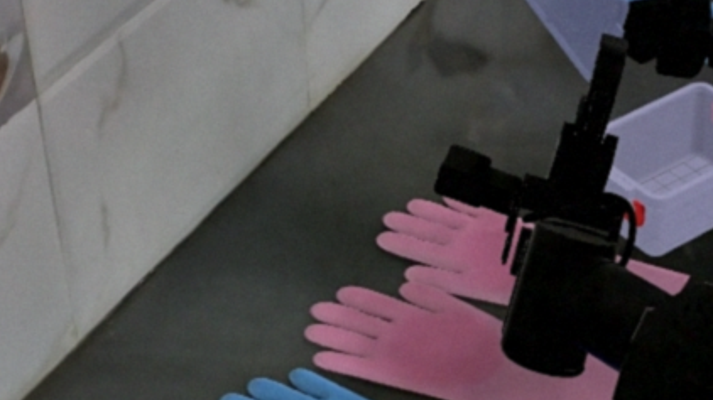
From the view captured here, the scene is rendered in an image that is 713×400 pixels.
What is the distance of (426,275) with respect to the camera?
199.6cm

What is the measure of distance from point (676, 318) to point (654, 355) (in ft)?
0.11

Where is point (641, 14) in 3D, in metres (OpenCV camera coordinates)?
(0.298, -0.195, 2.022)

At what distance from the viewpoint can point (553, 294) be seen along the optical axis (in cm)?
163.8

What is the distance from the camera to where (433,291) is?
6.484ft

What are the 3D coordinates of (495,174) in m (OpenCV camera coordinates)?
(0.130, -0.024, 1.803)

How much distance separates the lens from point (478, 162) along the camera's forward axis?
1.80 meters

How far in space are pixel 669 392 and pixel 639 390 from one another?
3.2cm

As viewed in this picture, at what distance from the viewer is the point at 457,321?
1938mm

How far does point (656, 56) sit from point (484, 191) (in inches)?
14.47

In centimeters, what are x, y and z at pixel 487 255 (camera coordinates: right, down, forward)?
(13.6, 5.8, 201.8)

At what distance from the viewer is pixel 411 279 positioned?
2002mm

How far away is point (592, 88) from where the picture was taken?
181.3 cm

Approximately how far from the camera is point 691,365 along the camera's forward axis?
56.24 inches

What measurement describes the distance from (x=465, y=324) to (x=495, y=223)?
165 millimetres

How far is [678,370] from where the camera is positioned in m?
1.44
